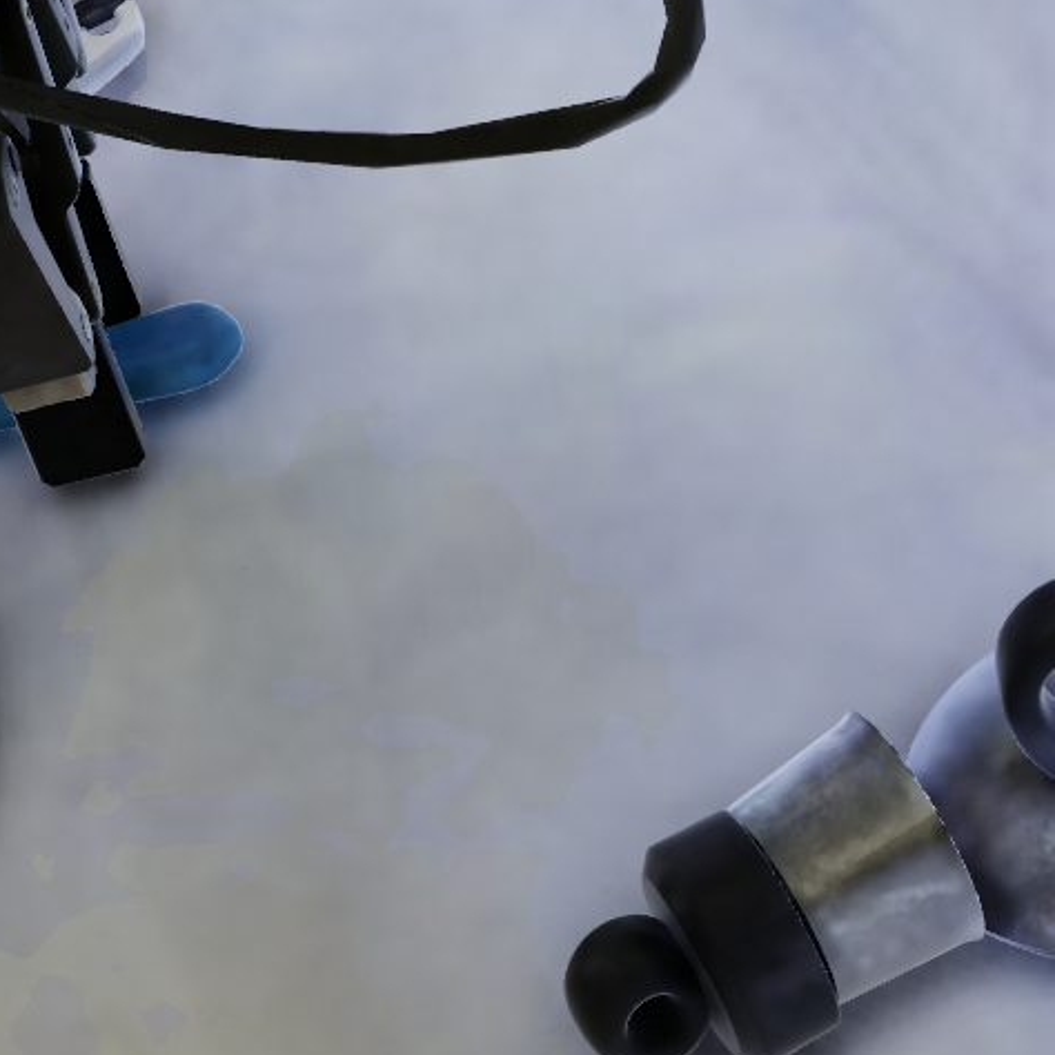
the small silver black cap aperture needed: 39 millimetres.
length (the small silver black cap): 65 millimetres.
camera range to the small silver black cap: 693 millimetres.
